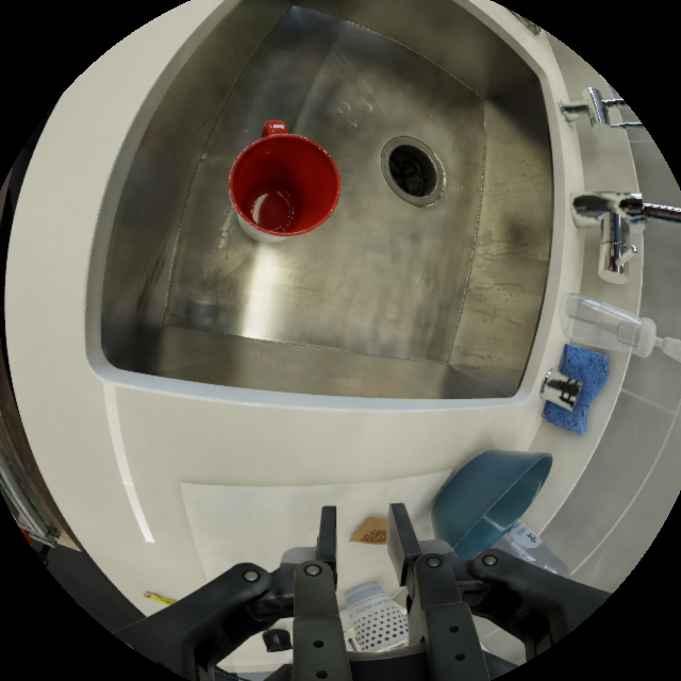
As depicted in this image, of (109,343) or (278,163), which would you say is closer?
(109,343)

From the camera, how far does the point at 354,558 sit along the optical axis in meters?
0.215

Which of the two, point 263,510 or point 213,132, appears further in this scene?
point 213,132

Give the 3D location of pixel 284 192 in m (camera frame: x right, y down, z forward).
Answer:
(-0.063, -0.168, 0.253)

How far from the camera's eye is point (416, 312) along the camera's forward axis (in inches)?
14.20

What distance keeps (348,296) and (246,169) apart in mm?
192

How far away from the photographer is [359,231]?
0.304 meters

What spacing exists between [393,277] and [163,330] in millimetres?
291

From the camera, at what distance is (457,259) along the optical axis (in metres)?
0.364

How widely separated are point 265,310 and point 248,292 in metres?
0.029

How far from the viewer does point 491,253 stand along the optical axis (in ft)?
1.095

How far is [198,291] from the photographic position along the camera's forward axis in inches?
9.99

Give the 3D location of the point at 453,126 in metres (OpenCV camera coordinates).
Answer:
(0.197, -0.373, 0.305)

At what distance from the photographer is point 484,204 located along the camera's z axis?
1.126 feet

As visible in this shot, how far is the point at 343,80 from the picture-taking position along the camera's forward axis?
231 mm

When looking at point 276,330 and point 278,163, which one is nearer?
point 278,163

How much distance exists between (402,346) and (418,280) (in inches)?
3.88

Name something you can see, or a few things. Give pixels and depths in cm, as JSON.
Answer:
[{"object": "blue bowl", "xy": [484, 493], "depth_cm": 17.0}, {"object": "sugar packet", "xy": [374, 533], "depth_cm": 19.9}, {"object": "faucet", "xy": [618, 272], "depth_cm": 15.9}, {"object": "clear soap pump bottle", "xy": [604, 333], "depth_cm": 17.8}, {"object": "patterned paper cup", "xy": [374, 608], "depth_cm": 20.7}]
